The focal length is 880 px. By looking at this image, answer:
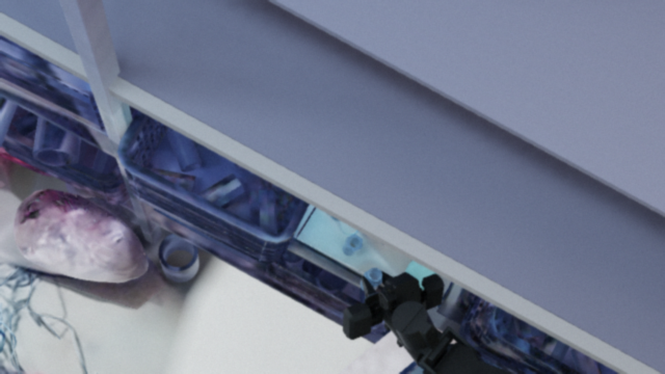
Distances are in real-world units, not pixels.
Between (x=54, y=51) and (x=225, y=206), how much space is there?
1.545ft

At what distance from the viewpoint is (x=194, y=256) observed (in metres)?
2.112

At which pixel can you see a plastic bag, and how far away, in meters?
(67, 217), 2.073 meters

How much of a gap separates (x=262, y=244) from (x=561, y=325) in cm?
51.0

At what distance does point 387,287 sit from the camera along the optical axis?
4.683 ft

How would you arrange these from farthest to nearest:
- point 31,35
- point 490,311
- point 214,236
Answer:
point 214,236
point 490,311
point 31,35

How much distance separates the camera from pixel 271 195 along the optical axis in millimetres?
1597

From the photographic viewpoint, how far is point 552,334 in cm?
122.5

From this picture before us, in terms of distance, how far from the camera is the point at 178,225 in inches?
78.78

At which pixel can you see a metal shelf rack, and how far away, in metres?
(99, 44), 1.090 metres

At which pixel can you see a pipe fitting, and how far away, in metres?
(188, 156), 1.596 metres

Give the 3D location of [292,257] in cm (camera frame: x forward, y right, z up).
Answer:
(194.2, -8.8, -15.5)

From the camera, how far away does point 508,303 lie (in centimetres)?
121.8

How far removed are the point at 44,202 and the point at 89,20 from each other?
1164 mm

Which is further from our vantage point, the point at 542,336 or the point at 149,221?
the point at 149,221

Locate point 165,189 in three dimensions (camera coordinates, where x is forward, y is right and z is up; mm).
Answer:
(1403, -266, -4)

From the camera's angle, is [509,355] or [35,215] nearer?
[509,355]

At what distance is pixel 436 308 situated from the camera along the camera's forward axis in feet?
5.358

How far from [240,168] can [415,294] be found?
1.362 ft

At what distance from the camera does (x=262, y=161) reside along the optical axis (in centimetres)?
122.3
